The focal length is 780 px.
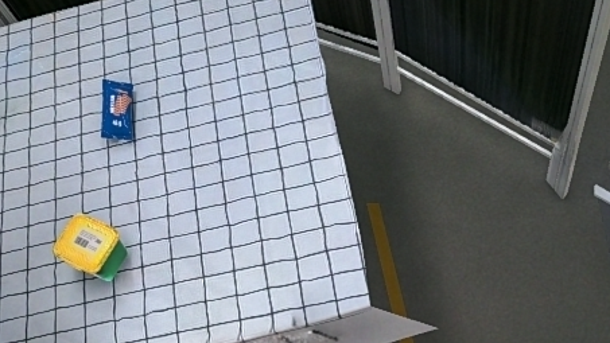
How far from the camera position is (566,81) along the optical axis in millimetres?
1542

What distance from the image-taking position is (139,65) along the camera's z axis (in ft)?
4.469

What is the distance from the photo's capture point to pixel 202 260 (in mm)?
1168

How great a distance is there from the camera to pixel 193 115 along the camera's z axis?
1.294 metres

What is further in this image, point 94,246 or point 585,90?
point 585,90

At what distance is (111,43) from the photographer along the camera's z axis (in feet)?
4.582

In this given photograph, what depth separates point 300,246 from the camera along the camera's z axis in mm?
1151

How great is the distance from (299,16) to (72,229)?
52.7 cm

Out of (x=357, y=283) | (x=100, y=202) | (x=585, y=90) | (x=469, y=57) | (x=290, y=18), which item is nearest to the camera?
(x=357, y=283)

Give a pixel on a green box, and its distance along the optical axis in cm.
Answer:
(111, 271), 116.1 cm

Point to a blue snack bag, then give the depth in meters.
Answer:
(112,94), 1.297 meters

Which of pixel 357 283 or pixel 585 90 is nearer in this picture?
pixel 357 283

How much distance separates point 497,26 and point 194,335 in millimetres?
869

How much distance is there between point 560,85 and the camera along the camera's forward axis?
156.4 centimetres

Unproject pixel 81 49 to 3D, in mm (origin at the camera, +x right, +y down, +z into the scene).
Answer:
(-407, -223, 1403)

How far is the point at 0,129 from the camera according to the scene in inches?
53.14

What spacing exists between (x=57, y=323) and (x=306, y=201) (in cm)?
41.8

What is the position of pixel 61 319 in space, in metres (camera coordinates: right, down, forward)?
(-0.367, 0.223, 1.161)

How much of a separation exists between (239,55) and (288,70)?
96mm
